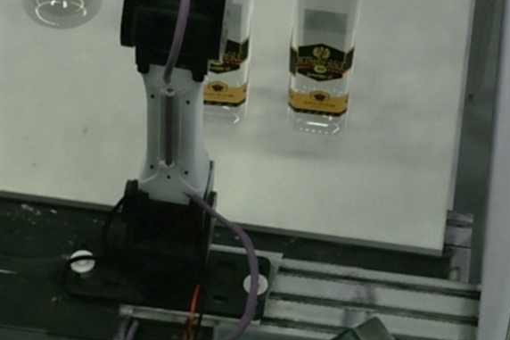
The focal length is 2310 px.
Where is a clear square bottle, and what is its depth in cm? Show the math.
Position in the image: (326, 61)
Edges: (289, 45), (354, 53)
Apparent span = √((354 − 289)² + (53 − 45)²) = 65 px
Physical span ≈ 6.6 cm
Depth = focal length × physical span / apparent span = 2310 × 6.6 / 65 = 234.6 cm
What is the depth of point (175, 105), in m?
2.107
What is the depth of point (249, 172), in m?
2.420
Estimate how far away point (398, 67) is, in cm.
251.1
